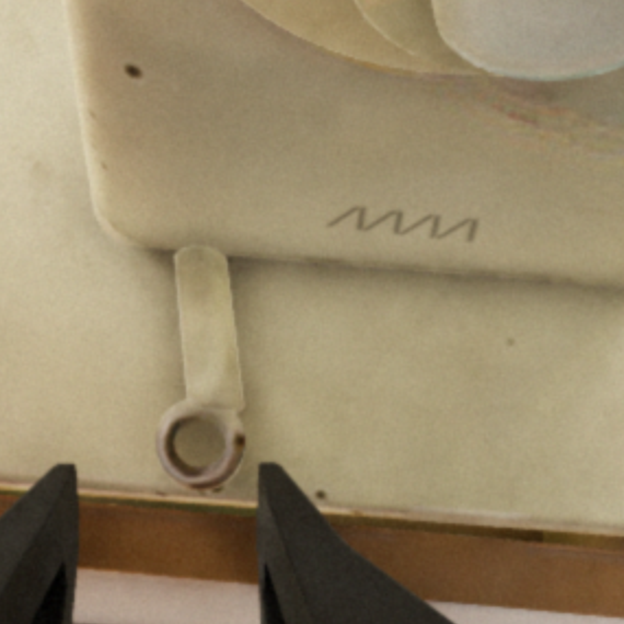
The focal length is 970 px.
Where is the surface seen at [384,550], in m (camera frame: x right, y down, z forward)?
(0.011, 0.038, 0.164)

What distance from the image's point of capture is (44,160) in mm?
185

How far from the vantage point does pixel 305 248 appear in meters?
0.177

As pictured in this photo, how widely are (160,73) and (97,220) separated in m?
0.054

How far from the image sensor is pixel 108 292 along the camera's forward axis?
175mm

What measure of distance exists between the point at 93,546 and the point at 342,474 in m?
0.043

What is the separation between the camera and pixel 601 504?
16.9cm

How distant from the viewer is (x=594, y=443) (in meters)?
0.173

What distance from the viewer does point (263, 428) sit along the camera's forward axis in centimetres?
16.8

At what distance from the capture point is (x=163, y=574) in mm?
159

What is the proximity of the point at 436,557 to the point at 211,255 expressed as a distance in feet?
0.205

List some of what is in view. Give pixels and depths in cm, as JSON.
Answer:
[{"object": "off-white ring-ended rod", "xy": [200, 316], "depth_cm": 16.8}]

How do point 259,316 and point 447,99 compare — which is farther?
point 259,316

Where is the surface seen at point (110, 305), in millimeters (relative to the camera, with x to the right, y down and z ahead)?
(-37, -1, 174)

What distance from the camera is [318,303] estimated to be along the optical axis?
0.585 feet

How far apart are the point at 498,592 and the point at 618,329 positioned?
0.170 ft
